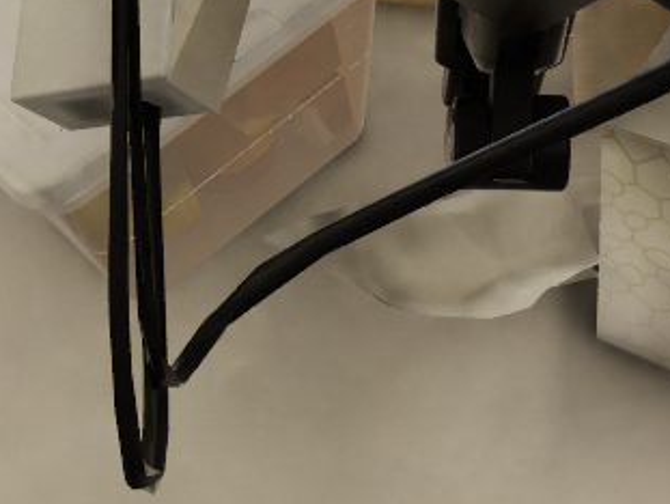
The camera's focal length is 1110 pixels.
Query: Is it the spot at pixel (93, 136) or the plastic bin near (259, 126) that's closer to the camera?
Result: spot at pixel (93, 136)
Query: Is the spot at pixel (356, 490) less than 30cm from the camera? (Y/N)
Result: N
Query: dist the plastic bin near (259, 126) to the spot at pixel (149, 9) (centimetres)? No need to be exact.
Result: 30
Query: Work out how far the spot at pixel (72, 145) is from the spot at pixel (175, 315). Give it in centimetres. No need to be exact.
Result: 12
